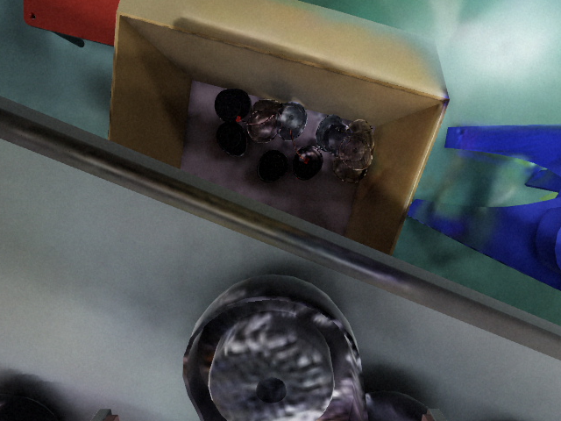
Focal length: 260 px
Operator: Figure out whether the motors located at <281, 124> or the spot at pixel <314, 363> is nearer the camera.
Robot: Checking the spot at pixel <314, 363> against the motors located at <281, 124>, the one with less depth is the spot at pixel <314, 363>.
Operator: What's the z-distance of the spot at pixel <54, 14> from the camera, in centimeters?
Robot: The spot at pixel <54, 14> has a depth from the camera of 58.2 cm.
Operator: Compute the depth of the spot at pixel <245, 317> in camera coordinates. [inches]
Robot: The distance between the lens and the spot at pixel <245, 317> is 3.7 in.
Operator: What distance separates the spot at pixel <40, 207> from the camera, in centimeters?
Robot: From where the picture was taken, the spot at pixel <40, 207> is about 11.6 cm away.
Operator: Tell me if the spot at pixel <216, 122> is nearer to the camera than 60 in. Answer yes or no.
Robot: Yes
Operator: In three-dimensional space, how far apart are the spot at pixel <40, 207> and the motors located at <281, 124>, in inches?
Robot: In the real scene, the spot at pixel <40, 207> and the motors located at <281, 124> are separated by 19.0 in, point to point.
